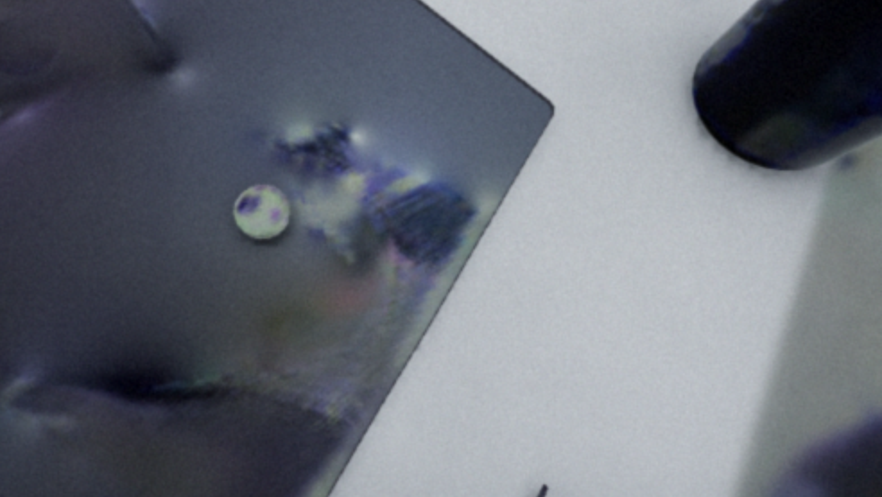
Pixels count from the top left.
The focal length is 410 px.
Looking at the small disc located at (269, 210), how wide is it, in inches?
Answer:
Best guess: 0.8 in.
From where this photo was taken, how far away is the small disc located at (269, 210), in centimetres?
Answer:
It's 15.1 cm away.
